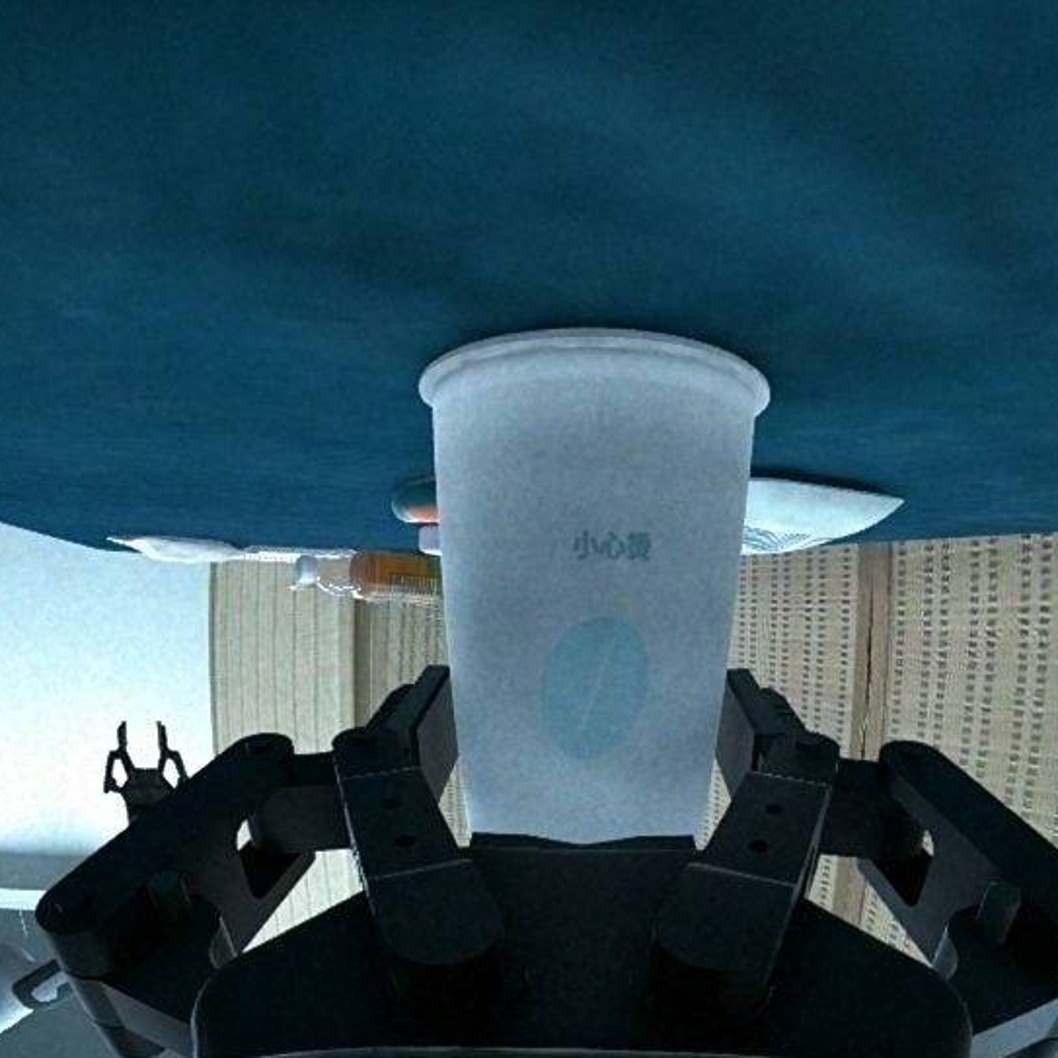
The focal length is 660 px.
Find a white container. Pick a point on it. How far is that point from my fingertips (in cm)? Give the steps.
Where the fingertips would meet: at (587, 709), depth: about 15.2 cm
White container: at (542, 560), depth: about 11.0 cm
Ahead = object depth - fingertip depth = 11.0 - 15.2 = -4.2 cm
Right of the fingertips: about -0.6 cm
Down from the fingertips: about -3.5 cm
Total distance = sqrt(ahead^2 + right^2 + down^2) = sqrt((-4.2)^2 + (-0.6)^2 + (-3.5)^2) = 5.5 cm
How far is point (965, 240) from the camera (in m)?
0.069
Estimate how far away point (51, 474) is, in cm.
22.5
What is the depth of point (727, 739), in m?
0.138
